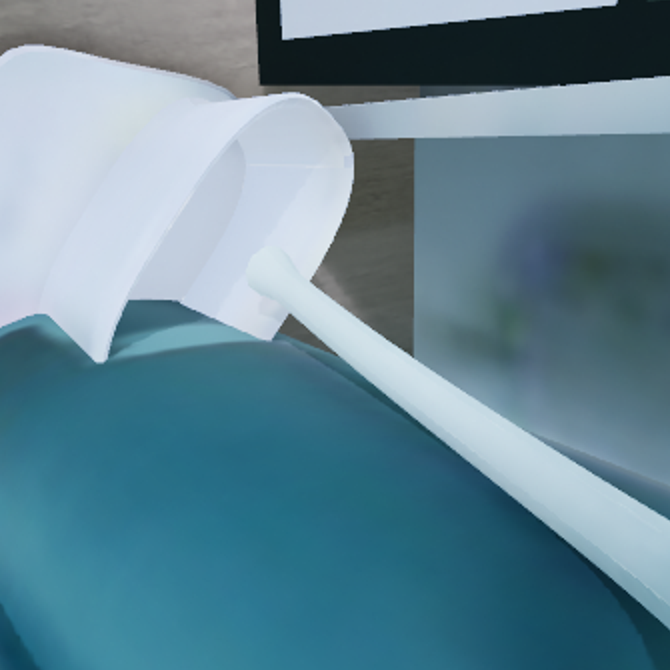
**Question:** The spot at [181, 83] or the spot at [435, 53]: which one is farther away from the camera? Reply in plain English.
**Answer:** Between the spot at [181, 83] and the spot at [435, 53], the greater distance from the camera belongs to the spot at [181, 83].

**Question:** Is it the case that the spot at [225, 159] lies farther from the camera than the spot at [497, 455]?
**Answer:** yes

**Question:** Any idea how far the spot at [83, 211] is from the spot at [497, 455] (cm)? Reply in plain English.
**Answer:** A string stretched from the spot at [83, 211] to the spot at [497, 455] would measure 16.5 cm.

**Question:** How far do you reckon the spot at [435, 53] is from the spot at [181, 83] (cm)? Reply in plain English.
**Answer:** A straight line from the spot at [435, 53] to the spot at [181, 83] would be 8.1 cm long.

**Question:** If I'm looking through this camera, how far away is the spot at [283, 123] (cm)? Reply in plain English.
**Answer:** The spot at [283, 123] lies at roughly 20.5 cm from the camera.

